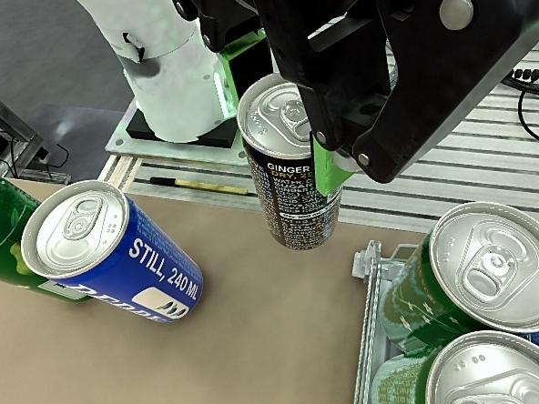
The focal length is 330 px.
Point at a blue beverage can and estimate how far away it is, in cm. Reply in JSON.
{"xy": [112, 243], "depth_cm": 15.7}
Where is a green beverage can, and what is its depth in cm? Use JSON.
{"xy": [500, 274], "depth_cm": 12.7}
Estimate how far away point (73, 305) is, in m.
0.273
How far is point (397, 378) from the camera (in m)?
0.151
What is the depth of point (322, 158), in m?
0.118
